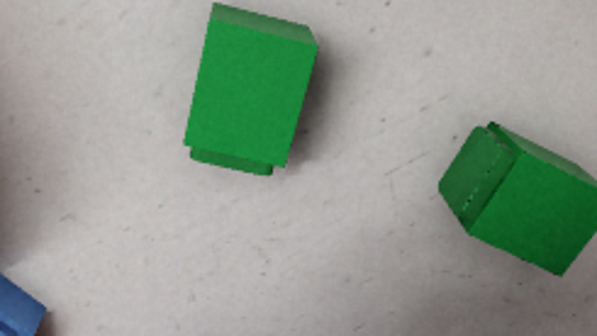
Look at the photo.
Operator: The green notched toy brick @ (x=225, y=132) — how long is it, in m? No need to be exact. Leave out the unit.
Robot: 0.05
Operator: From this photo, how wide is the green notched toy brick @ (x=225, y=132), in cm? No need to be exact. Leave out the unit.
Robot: 3
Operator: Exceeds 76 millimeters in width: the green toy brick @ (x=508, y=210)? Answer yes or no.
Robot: No
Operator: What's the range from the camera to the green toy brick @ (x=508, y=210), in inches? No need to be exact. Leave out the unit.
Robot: 9
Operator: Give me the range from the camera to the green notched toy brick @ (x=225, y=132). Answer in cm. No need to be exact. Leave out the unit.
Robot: 20
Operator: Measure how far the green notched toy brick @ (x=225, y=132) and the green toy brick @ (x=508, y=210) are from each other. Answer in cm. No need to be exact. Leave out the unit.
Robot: 9
